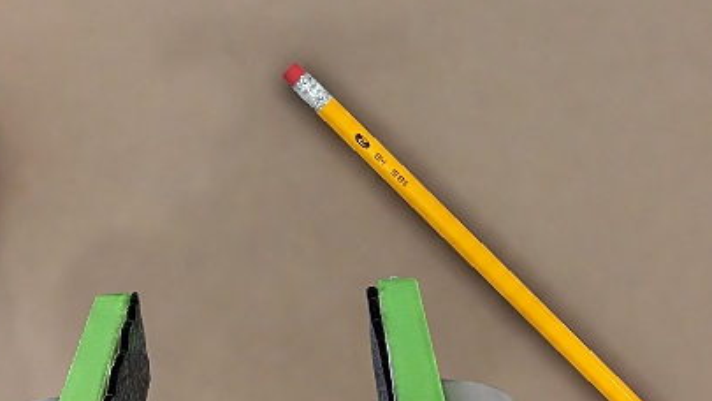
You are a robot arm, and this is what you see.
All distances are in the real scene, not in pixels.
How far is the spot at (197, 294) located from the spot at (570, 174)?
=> 13 centimeters
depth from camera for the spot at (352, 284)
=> 27 centimeters
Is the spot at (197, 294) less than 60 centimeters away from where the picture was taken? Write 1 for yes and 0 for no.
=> 1
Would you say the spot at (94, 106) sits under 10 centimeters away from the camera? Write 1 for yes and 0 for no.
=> 0
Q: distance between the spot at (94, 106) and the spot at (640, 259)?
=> 19 centimeters
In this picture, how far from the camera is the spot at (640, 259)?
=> 28 centimeters
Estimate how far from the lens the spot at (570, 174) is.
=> 27 centimeters
